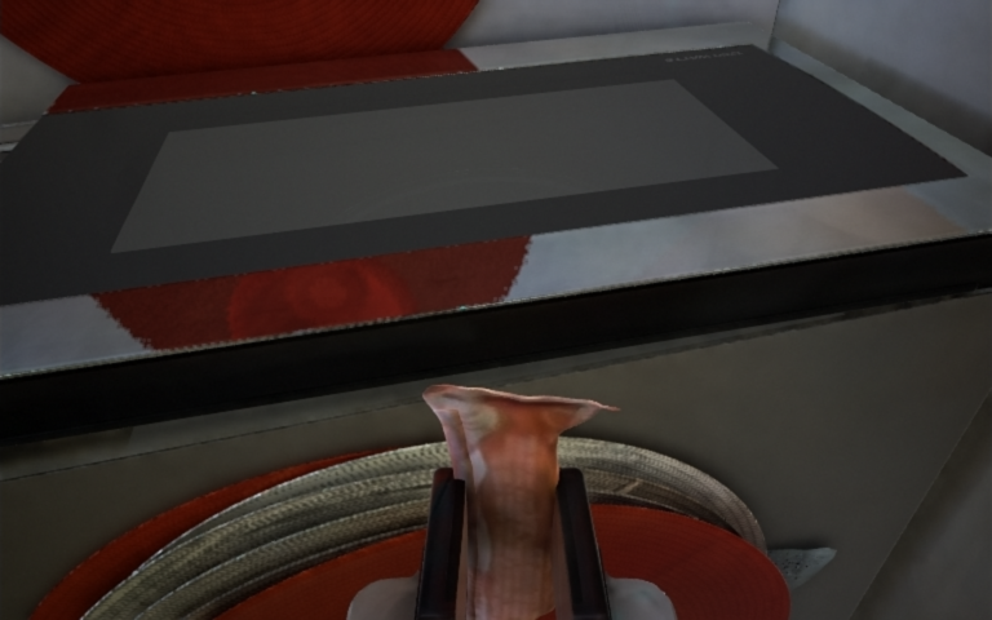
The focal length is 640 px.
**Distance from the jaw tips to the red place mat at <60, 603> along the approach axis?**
Approx. 6.5 centimeters.

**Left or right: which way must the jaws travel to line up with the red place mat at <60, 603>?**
Left, no doubt.

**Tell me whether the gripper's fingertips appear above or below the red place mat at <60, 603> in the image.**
The gripper's fingertips appear above the red place mat at <60, 603> in the image.

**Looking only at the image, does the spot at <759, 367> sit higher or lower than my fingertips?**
In the image, the spot at <759, 367> appears higher than the fingertips.

